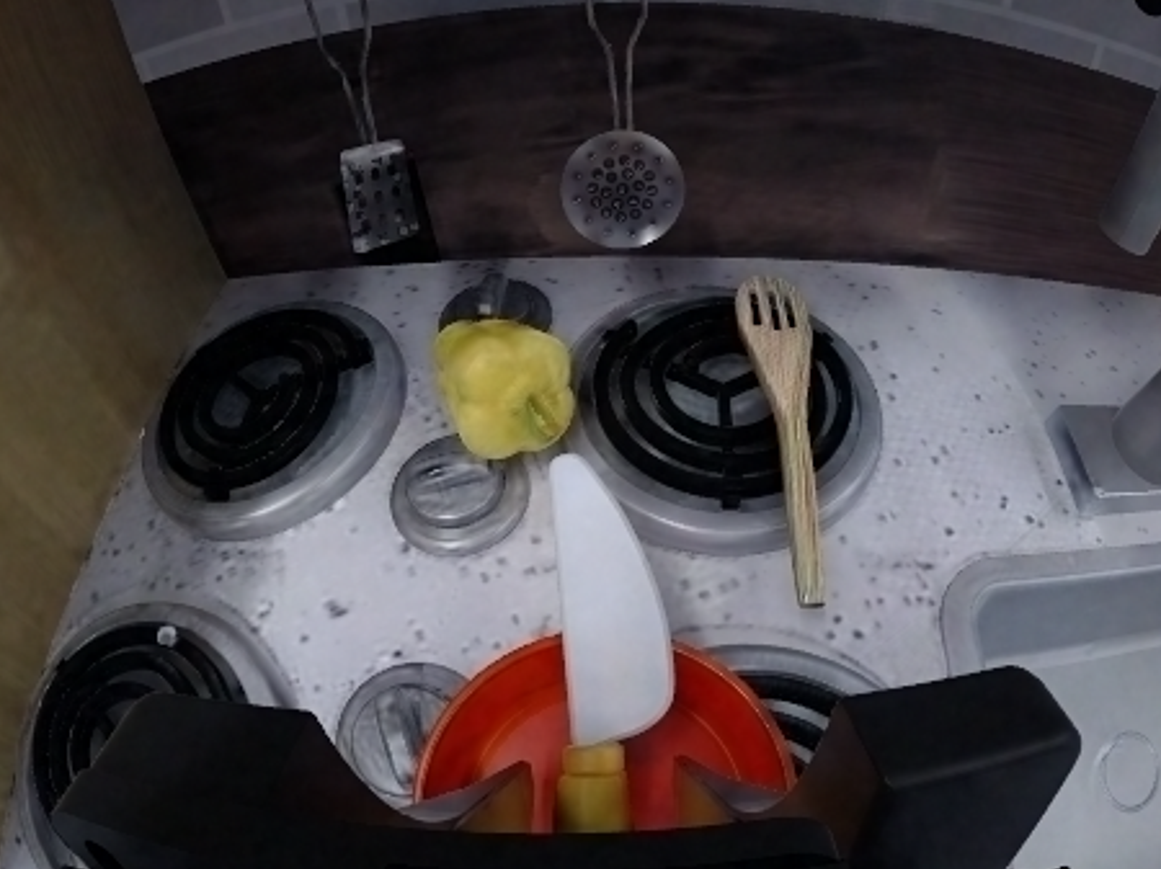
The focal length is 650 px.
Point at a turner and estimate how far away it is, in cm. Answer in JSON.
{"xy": [354, 161], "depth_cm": 22.6}
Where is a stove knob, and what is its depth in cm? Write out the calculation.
Pixel: (460, 486)
Opposite edges: (419, 518), (481, 456)
Span in pixels = √((481 − 419)² + (518 − 456)²) = 88 px
Actual span ≈ 3.1 cm
Distance from the camera = focal length × actual span ÷ span in pixels = 650 × 3.1 ÷ 88 = 22.9 cm
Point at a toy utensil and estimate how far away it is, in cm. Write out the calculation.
Pixel: (602, 581)
Opposite edges: (562, 643), (670, 642)
Span in pixels = √((670 − 562)² + (643 − 642)²) = 108 px
Actual span ≈ 2.6 cm
Distance from the camera = focal length × actual span ÷ span in pixels = 650 × 2.6 ÷ 108 = 15.6 cm
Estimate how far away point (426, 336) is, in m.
0.30
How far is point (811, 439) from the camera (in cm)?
22.8
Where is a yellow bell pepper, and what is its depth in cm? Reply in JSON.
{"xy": [499, 359], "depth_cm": 21.2}
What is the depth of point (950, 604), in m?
0.20
